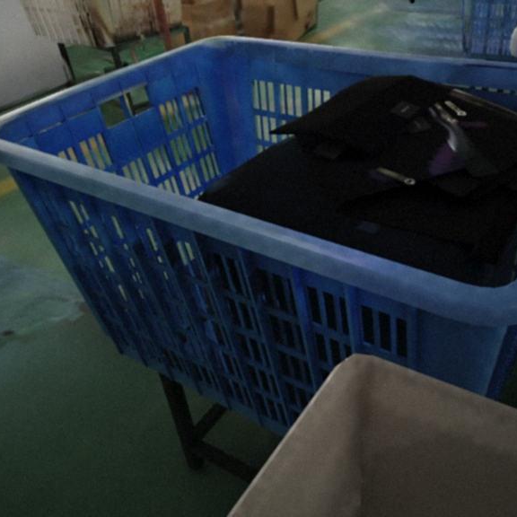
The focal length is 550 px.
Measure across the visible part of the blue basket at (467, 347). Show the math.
Physical size ≈ 61.1 cm
Opposite edges: (274, 432), (310, 44)
Size in the image = √((310 − 274)² + (432 − 44)²) = 390 px
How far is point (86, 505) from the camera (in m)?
1.020
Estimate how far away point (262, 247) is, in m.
0.469
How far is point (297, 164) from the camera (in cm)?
68.0
